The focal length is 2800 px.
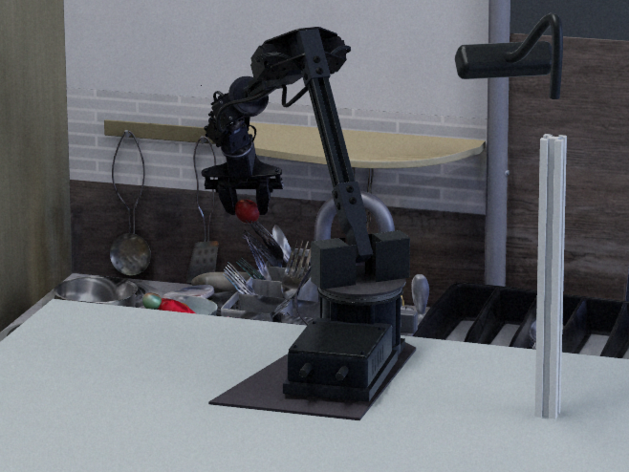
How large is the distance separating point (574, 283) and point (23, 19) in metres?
0.801

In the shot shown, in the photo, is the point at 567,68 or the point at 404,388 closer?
the point at 404,388

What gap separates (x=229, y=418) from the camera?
2975mm

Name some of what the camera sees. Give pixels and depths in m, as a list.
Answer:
- slotted spatula (202, 251): 3.826 m
- skimmer ladle (127, 246): 3.861 m
- tap lever (422, 283): 3.605 m
- silver fork (290, 286): 3.488 m

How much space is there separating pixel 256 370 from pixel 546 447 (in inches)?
15.02

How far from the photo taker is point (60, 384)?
3.073 m

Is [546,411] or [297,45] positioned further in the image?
[297,45]

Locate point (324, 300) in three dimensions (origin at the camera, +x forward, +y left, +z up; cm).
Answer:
(311.9, -1.1, -7.2)

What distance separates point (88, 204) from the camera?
3.866m

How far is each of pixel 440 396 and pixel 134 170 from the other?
3.022 ft

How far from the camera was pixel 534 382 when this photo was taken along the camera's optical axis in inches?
120.88

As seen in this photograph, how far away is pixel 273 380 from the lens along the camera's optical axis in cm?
307.1

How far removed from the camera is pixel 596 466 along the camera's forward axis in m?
2.841

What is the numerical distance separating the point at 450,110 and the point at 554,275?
0.779 meters

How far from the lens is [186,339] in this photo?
320.8 centimetres

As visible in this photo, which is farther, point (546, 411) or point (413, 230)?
point (413, 230)

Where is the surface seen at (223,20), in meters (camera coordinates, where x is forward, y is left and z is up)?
(3.725, 0.121, 0.286)

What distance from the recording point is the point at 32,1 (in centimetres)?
368.1
